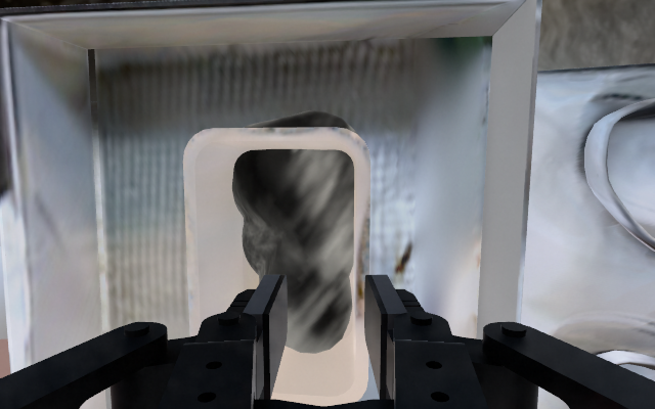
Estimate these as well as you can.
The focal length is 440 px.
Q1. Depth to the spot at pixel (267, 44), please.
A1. ~10.0 inches.

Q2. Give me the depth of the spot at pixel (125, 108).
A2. ~10.6 inches.

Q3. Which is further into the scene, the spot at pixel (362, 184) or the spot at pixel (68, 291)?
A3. The spot at pixel (68, 291).

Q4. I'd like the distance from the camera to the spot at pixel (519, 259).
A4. ~7.2 inches.

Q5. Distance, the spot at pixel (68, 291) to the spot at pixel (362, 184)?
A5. ~7.3 inches.

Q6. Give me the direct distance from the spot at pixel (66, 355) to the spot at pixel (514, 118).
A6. ~7.3 inches.

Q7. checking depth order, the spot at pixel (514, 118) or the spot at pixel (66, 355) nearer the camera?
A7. The spot at pixel (66, 355).

